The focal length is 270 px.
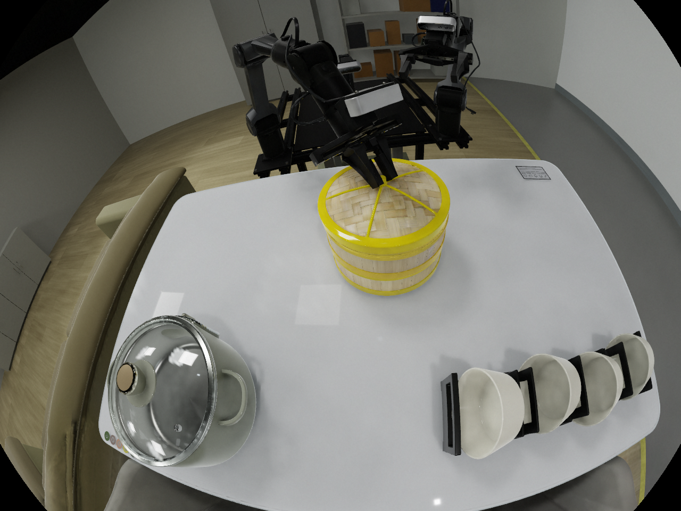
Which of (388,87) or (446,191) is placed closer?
(388,87)

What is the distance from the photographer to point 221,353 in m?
0.34

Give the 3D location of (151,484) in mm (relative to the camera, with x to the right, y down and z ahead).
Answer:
(-388, 470, 304)

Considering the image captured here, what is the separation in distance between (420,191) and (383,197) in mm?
60

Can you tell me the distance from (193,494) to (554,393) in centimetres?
73.3

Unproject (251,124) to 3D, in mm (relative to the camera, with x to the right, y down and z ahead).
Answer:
(-260, -383, 694)

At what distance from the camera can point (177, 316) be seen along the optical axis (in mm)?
352

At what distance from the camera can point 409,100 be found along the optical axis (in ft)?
3.19

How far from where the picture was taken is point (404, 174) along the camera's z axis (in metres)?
0.41

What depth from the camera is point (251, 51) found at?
41.8 cm

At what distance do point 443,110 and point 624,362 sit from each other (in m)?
0.78

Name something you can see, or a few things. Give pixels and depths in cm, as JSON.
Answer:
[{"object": "black bowl rack", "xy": [453, 389], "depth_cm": 28.9}, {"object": "electric cooking pot", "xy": [231, 377], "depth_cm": 32.5}, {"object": "cookware", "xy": [152, 431], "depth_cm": 23.0}, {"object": "bamboo steamer basket", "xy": [356, 260], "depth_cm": 40.5}]

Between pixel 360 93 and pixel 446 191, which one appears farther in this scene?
pixel 446 191

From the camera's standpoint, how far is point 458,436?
252mm

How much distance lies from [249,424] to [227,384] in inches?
3.48

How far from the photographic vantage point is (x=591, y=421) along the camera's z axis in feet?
0.69

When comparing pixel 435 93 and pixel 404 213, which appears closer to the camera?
pixel 404 213

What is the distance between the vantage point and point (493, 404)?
0.881 ft
